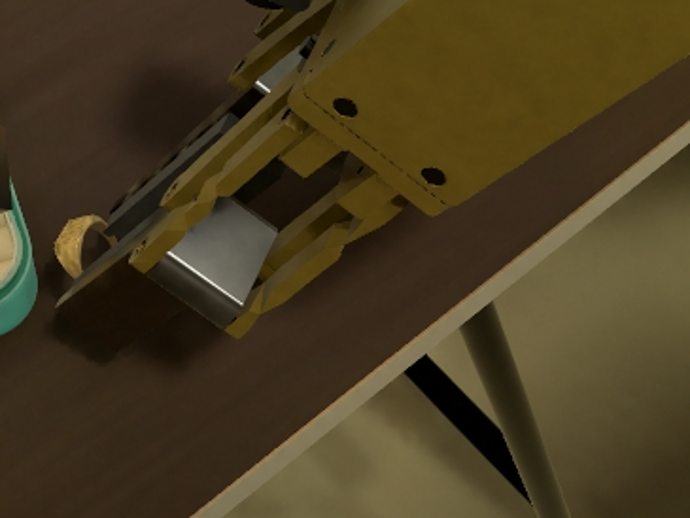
Give the depth of the surface at (x=537, y=97) relative to the camera. Answer in mm. Answer: 301
closer to camera: the surface at (x=454, y=360) or the surface at (x=212, y=433)? Answer: surface at (x=212, y=433)
which is nearer, the surface at (x=592, y=33) or the gold ring at (x=69, y=246) Answer: surface at (x=592, y=33)
Distance from camera: which is greater, the surface at (x=104, y=295) or the surface at (x=89, y=339)? Answer: surface at (x=89, y=339)
Camera distance of the surface at (x=17, y=224) (mm)? Answer: 499
